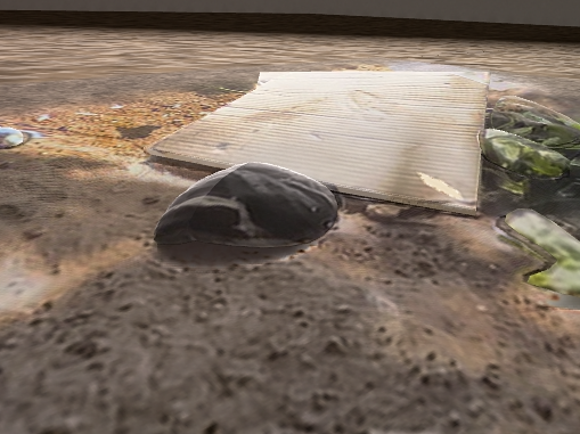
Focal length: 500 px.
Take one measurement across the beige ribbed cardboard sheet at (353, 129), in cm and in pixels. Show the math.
Actual size ≈ 30.7 cm
Edges: (207, 114), (479, 143)
Size in the image = √((479 - 207)² + (143 - 114)²) = 274 px
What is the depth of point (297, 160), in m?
0.431
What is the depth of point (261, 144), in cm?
47.1
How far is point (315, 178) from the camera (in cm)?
39.0
